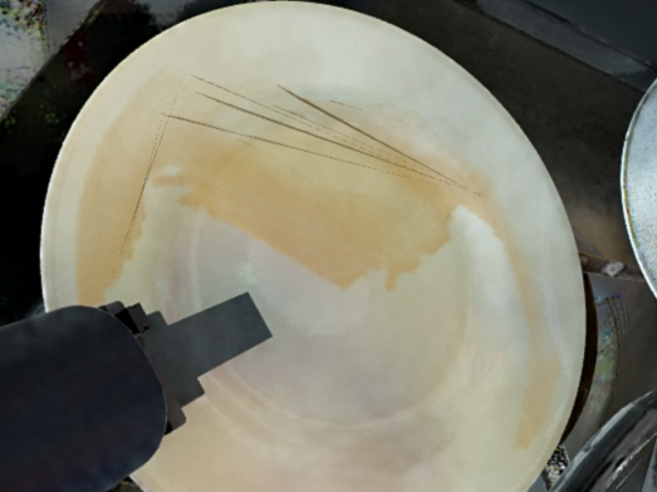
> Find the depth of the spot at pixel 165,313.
37.1 cm
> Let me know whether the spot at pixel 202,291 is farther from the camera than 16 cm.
Yes
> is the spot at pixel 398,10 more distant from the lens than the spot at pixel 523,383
Yes
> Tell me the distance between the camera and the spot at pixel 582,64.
46.4 cm
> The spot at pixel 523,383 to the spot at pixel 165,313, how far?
17.5 cm
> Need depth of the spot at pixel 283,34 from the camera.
42.3 cm
